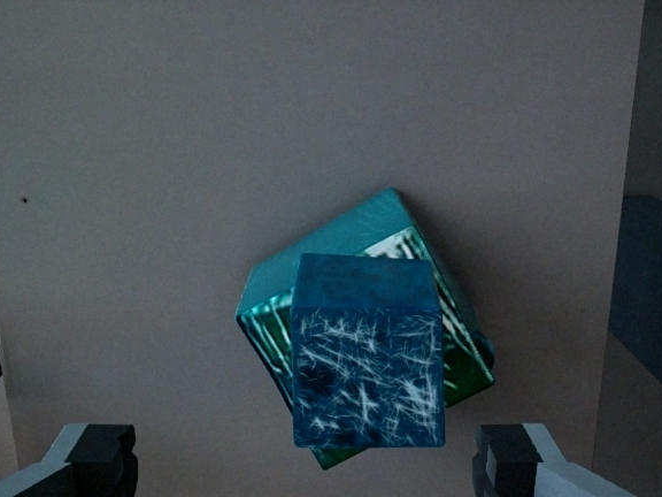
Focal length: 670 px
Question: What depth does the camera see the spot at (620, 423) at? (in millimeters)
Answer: 1234 mm

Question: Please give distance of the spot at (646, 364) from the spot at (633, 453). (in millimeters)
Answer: 526 mm

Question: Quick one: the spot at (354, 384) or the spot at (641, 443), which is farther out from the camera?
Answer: The spot at (641, 443)

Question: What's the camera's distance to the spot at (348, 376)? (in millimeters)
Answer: 234 mm

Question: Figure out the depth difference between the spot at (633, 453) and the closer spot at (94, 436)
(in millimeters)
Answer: 1109 mm

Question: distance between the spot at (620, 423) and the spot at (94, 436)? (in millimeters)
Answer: 1265 mm

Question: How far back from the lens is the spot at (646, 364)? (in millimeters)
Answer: 818 mm

